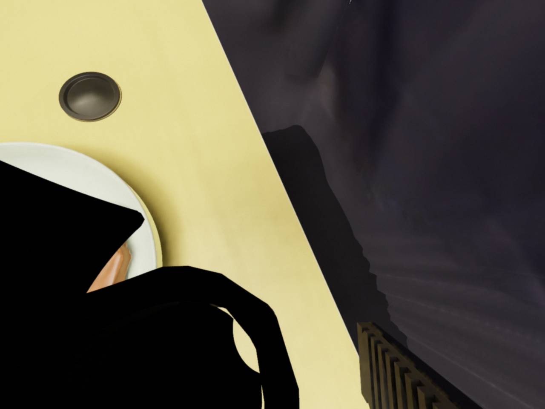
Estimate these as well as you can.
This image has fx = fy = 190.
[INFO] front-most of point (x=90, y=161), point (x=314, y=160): point (x=90, y=161)
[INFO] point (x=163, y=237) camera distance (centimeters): 16.4
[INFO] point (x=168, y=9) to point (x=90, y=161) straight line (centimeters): 20.4
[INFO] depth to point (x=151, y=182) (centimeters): 17.3
